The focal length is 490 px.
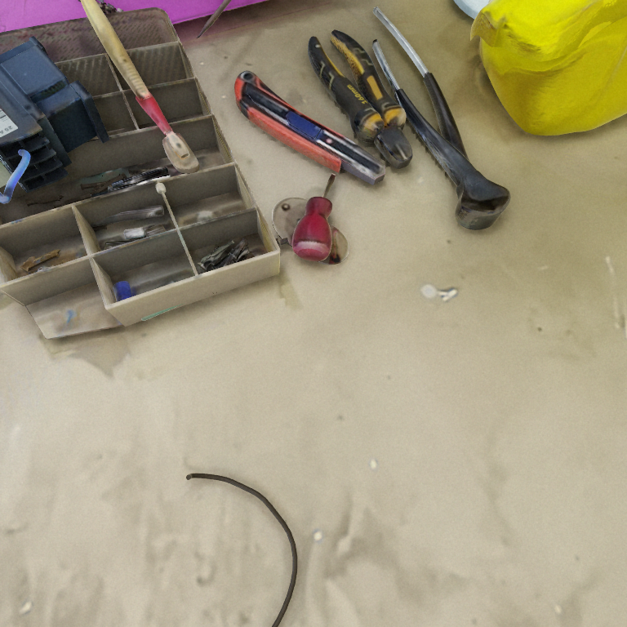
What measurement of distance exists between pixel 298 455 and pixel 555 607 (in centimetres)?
19.6

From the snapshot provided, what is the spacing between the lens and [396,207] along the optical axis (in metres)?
0.416

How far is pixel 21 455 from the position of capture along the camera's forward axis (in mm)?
326

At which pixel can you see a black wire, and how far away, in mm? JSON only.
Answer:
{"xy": [276, 624], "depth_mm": 301}

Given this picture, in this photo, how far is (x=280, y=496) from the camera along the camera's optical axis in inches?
12.99

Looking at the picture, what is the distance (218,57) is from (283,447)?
36.0 centimetres

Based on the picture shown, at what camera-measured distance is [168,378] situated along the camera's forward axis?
13.81 inches

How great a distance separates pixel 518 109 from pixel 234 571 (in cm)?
44.0

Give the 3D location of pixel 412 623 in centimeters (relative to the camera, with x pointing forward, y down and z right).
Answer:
(31.1, 19.8, 6.3)

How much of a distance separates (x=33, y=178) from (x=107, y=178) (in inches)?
2.62

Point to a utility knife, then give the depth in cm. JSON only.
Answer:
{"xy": [344, 152], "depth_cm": 41.1}

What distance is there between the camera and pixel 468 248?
0.408 metres

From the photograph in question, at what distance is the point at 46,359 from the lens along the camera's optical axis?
13.71 inches

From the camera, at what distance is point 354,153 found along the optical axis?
0.412 metres

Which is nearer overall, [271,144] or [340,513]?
[340,513]

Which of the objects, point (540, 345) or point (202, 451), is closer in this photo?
point (202, 451)

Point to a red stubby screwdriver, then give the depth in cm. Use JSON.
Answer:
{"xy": [310, 240], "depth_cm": 36.5}

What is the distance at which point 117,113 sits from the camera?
0.393 metres

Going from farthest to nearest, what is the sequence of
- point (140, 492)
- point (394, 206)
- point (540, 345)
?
point (394, 206) → point (540, 345) → point (140, 492)

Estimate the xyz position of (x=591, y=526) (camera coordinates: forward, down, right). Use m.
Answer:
(0.340, 0.149, 0.194)
